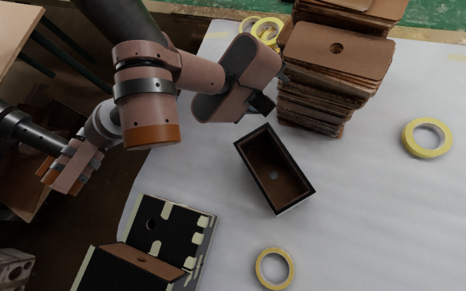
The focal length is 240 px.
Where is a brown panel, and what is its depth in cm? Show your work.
Location: (374, 54)
Opposite edges: (290, 36), (388, 62)
Span in pixels = √((388 - 290)² + (62 - 36)²) = 101 px
Actual span ≈ 19.3 cm
Distance = focal length · actual span / span in pixels = 240 · 19.3 / 101 = 45.9 cm
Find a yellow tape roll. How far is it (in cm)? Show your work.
Location: (440, 129)
Opposite edges: (417, 118), (436, 156)
Span in pixels = √((436 - 417)² + (156 - 118)²) = 42 px
Actual span ≈ 11.2 cm
Distance = focal length · actual span / span in pixels = 240 · 11.2 / 42 = 64.0 cm
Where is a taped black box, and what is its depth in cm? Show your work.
Location: (182, 222)
Opposite edges: (129, 217), (209, 245)
Span in pixels = √((209 - 129)² + (245 - 217)²) = 85 px
Actual span ≈ 23.2 cm
Distance = focal length · actual span / span in pixels = 240 · 23.2 / 85 = 65.5 cm
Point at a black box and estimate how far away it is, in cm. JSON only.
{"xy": [107, 265], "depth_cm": 51.0}
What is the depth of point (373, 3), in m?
0.440
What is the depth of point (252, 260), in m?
0.654
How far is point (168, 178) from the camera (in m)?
0.779
